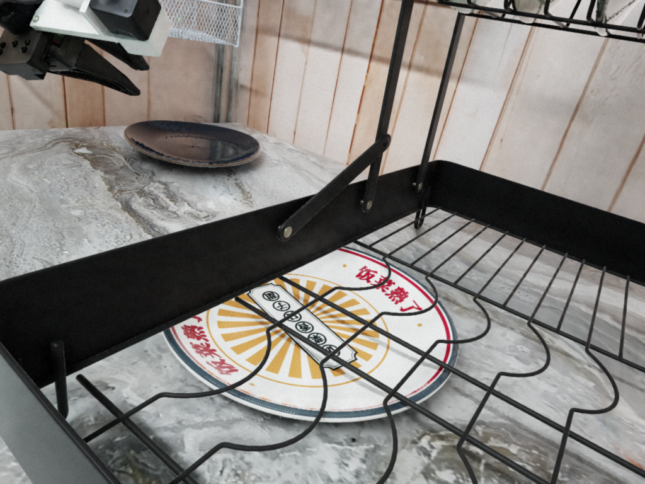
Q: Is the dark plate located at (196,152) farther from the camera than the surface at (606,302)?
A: Yes.
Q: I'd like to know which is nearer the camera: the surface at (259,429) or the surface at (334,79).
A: The surface at (259,429).
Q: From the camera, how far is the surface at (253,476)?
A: ~182 millimeters.
